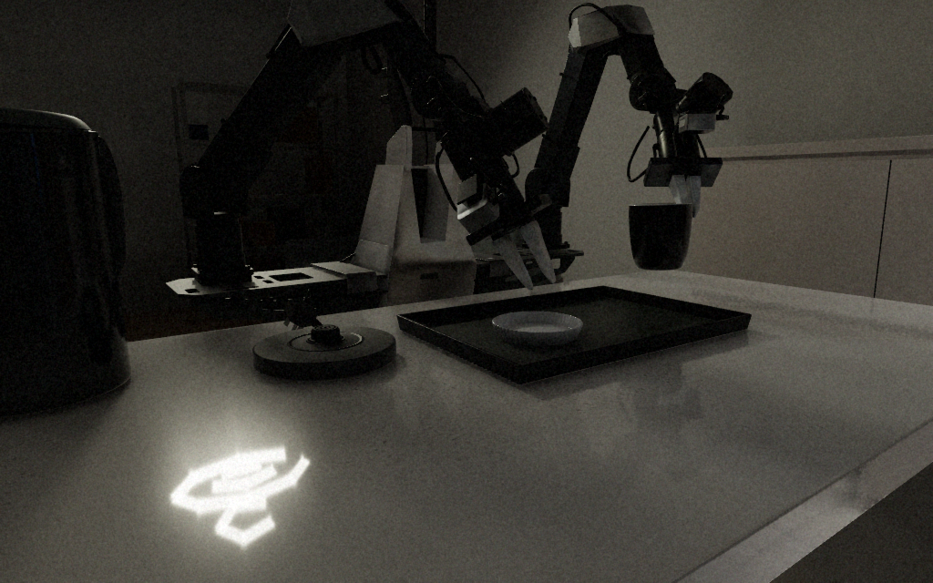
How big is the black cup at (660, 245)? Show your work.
Actual size: about 9.9 cm
Edges: (660, 203), (660, 270)
Size in pixels = 270 - 203 = 67 px
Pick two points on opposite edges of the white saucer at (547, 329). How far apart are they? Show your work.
Actual size: about 9.5 cm
Edges: (493, 328), (581, 328)
Size in pixels = 581 - 493 = 88 px
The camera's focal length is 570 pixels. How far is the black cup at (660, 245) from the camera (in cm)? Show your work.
Distance = focal length * actual size / size in pixels = 570 * 9.9 / 67 = 84.2 cm
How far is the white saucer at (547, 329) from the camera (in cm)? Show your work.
Distance = focal length * actual size / size in pixels = 570 * 9.5 / 88 = 61.5 cm
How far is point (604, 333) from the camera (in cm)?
65.7
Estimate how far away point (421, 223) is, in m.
1.088
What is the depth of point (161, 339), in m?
0.661
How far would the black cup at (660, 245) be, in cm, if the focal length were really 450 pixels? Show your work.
Distance = focal length * actual size / size in pixels = 450 * 9.9 / 67 = 66.5 cm
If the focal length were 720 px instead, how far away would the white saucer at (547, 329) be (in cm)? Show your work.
Distance = focal length * actual size / size in pixels = 720 * 9.5 / 88 = 77.7 cm
